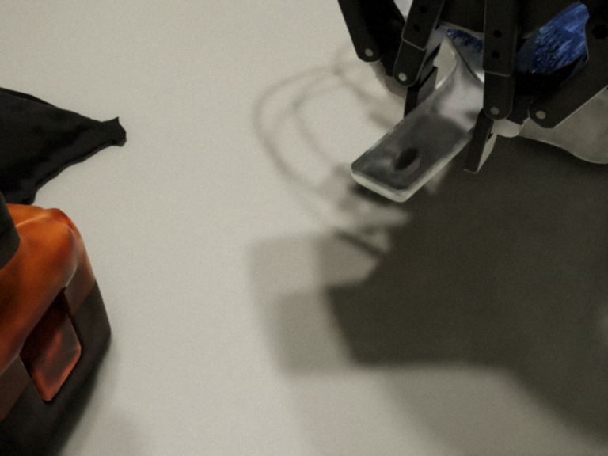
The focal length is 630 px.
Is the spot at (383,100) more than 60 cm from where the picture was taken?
no

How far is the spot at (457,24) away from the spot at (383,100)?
14.7 cm

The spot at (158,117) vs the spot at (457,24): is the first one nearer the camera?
no

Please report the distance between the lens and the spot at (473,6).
24.4 cm

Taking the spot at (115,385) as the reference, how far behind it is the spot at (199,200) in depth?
7.5 cm

